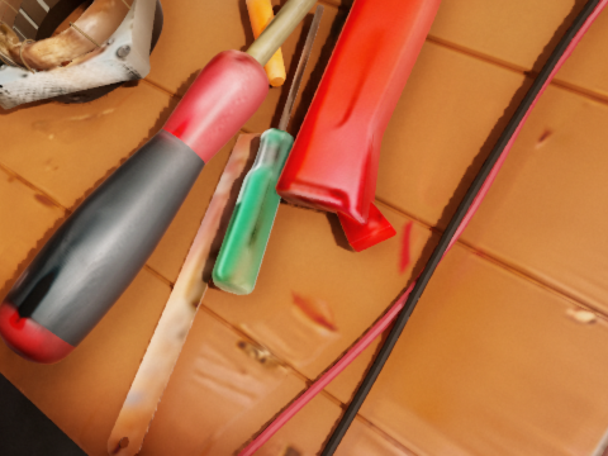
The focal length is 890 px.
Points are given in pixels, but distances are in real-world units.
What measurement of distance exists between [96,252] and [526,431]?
0.448 feet

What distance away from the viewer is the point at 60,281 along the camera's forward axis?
271 mm

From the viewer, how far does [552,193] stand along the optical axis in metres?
0.254

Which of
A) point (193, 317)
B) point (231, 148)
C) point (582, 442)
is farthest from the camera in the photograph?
point (231, 148)

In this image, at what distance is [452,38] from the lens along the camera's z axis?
0.293 meters

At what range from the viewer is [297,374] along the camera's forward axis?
0.263 meters

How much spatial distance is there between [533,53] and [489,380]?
105 mm

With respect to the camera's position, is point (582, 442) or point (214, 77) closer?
point (582, 442)

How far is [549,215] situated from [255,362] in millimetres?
96

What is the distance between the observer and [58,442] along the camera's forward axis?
0.539 m

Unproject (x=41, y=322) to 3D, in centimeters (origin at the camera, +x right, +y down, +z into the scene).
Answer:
(-8.0, 2.9, 27.0)

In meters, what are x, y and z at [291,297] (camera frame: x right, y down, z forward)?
(-0.004, 0.021, 0.273)

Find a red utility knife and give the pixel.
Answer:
(340,180)

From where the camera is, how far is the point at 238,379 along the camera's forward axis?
26.7cm

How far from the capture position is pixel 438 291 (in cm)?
25.5

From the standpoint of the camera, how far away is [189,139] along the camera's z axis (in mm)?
287

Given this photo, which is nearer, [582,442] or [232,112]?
[582,442]

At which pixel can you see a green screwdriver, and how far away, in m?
(259, 191), 0.278 m

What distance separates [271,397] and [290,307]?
0.028 m
